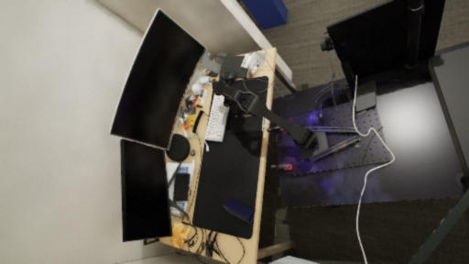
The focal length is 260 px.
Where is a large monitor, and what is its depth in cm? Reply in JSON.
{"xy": [140, 102], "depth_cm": 143.6}
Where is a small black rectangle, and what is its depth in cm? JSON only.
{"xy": [179, 184], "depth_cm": 157.5}
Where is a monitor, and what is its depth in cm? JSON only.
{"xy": [136, 181], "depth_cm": 134.7}
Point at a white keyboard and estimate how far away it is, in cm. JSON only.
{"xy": [222, 115], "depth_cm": 155.2}
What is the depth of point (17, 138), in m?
1.180
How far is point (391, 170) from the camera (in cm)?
106.6
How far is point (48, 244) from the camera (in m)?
1.269
